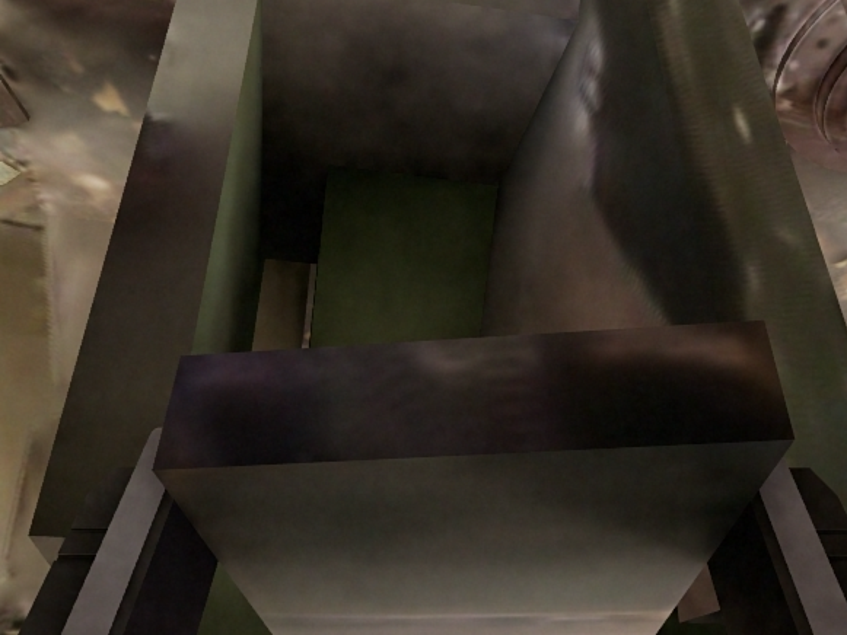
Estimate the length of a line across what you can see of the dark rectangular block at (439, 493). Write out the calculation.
Physical size ≈ 7.3 cm
Opposite edges: (181, 509), (769, 473)
Size in the image = √((769 − 181)² + (509 − 473)²) = 589 px
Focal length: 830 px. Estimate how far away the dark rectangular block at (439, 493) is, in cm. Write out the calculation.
Depth = focal length × physical size / size in the image = 830 × 7.3 / 589 = 10.3 cm
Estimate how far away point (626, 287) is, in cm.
61.5
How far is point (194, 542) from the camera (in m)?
0.112
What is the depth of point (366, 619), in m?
0.146
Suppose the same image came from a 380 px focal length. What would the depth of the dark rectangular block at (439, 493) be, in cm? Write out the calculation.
Depth = focal length × physical size / size in the image = 380 × 7.3 / 589 = 4.7 cm
